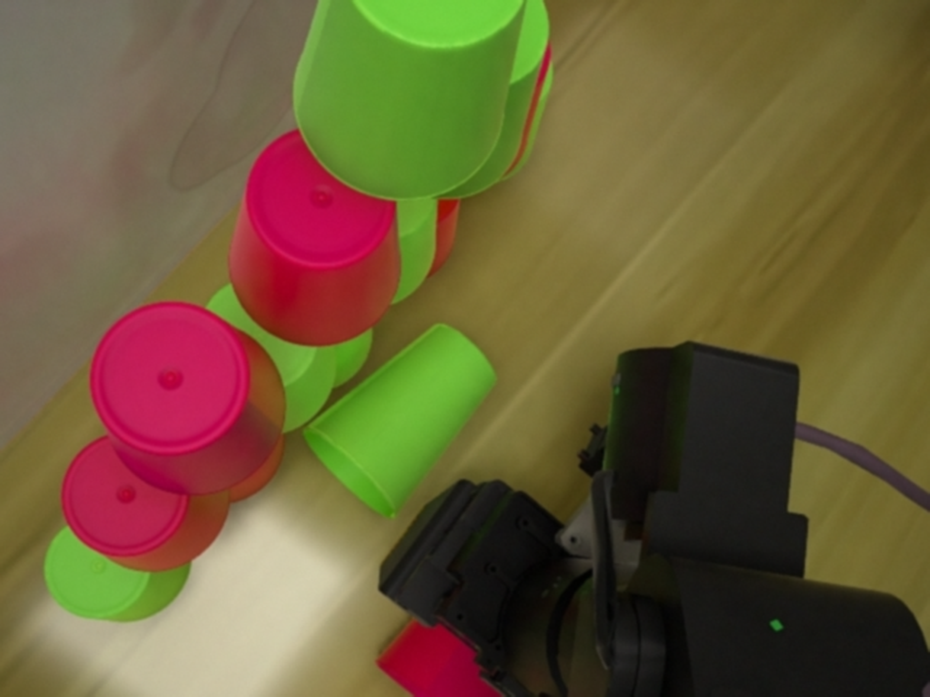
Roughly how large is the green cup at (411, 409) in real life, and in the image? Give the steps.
Real size ≈ 9.8 cm
Edge pixels: (340, 481), (476, 345)
Size in pixels = √((476 - 340)² + (481 - 345)²) = 192 px
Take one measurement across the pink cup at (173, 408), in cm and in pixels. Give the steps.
Real size ≈ 5.4 cm
Edge pixels: (122, 460), (248, 334)
Size in pixels = √((248 - 122)² + (460 - 334)²) = 178 px
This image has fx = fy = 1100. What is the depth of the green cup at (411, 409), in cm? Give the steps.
Depth = focal length × real size / size in pixels = 1100 × 9.8 / 192 = 56.1 cm
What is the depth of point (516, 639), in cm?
41.7
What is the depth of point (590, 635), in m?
0.295
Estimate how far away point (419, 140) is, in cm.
27.4
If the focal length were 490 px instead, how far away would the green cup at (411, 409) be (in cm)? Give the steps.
Depth = focal length × real size / size in pixels = 490 × 9.8 / 192 = 25.0 cm
